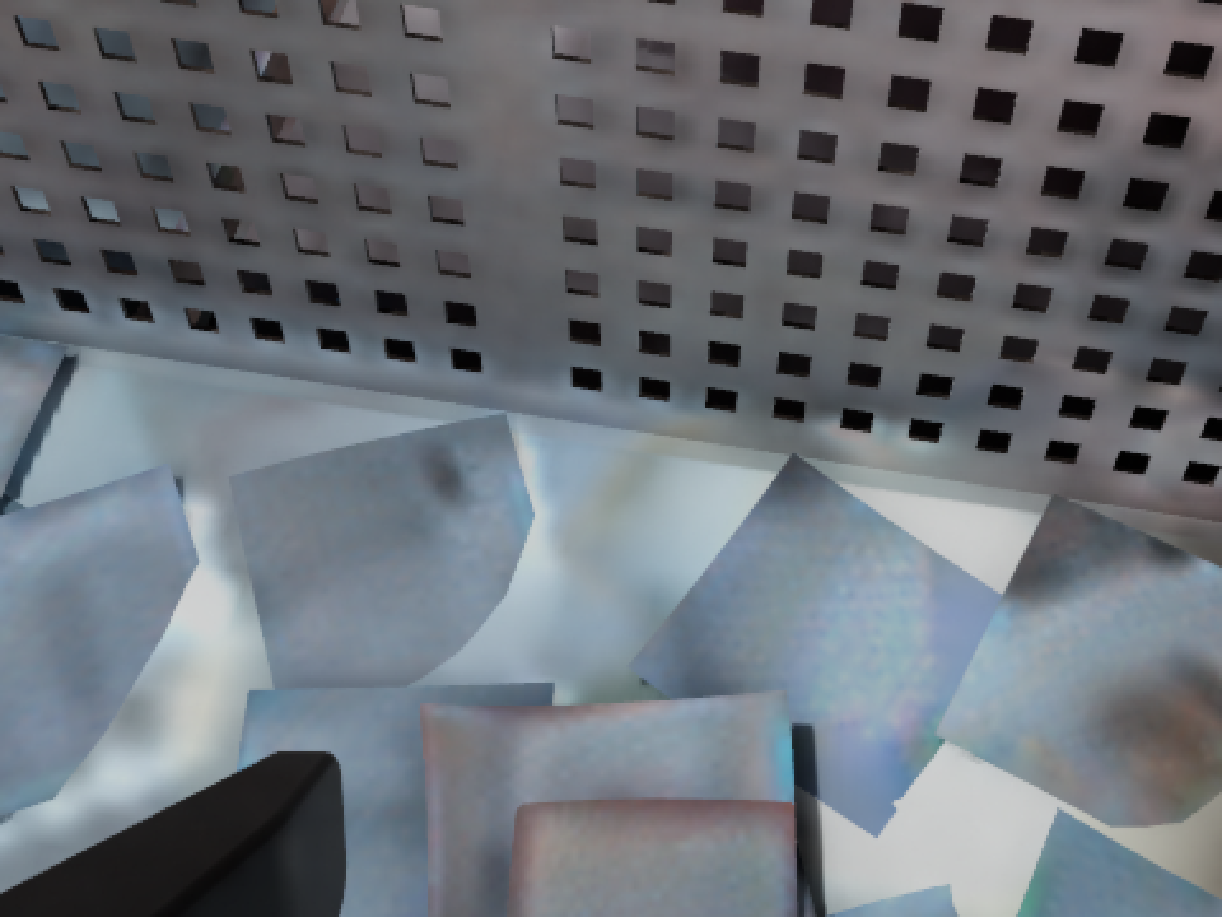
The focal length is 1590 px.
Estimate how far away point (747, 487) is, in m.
0.285
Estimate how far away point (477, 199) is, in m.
0.252
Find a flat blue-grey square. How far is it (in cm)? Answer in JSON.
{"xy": [821, 604], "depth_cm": 27.2}
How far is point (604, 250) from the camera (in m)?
0.256
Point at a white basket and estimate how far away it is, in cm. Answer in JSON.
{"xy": [579, 620], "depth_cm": 27.3}
